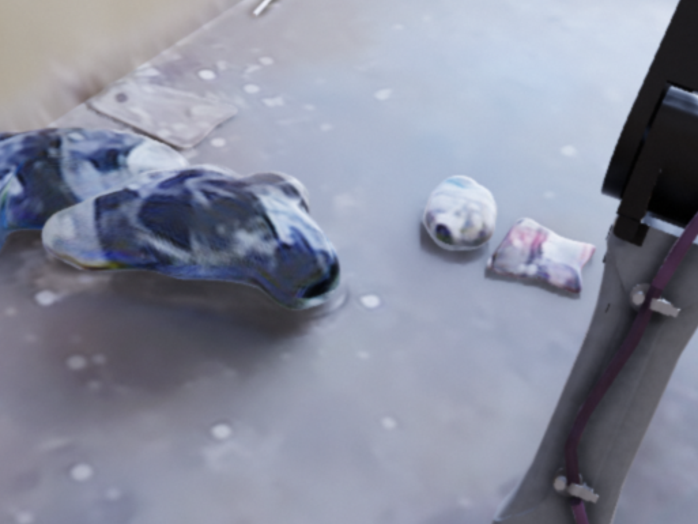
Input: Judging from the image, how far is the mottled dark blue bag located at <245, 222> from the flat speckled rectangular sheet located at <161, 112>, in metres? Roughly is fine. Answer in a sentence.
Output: The actual distance between the mottled dark blue bag located at <245, 222> and the flat speckled rectangular sheet located at <161, 112> is close to 0.30 m.
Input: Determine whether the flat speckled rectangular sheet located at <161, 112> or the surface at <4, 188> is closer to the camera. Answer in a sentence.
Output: Of the flat speckled rectangular sheet located at <161, 112> and the surface at <4, 188>, the one in front from the camera's view is the surface at <4, 188>.
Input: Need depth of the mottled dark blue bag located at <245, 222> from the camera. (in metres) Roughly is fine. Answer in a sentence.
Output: The estimated depth of the mottled dark blue bag located at <245, 222> from the camera is 0.88 m.
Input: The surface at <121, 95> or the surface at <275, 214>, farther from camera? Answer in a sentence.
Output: In this photo, of the surface at <121, 95> and the surface at <275, 214>, the more distant one is the surface at <121, 95>.
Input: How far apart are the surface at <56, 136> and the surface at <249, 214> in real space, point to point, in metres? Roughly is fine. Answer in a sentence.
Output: As the crow flies, the surface at <56, 136> to the surface at <249, 214> is 0.21 m.
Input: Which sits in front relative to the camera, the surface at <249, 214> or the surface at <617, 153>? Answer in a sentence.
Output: Of the surface at <249, 214> and the surface at <617, 153>, nearest the camera position is the surface at <617, 153>.
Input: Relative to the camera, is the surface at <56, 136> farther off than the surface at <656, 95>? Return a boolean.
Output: true
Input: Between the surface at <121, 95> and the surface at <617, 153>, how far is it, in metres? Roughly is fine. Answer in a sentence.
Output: Taking depth into account, the surface at <617, 153> and the surface at <121, 95> are 0.76 m apart.
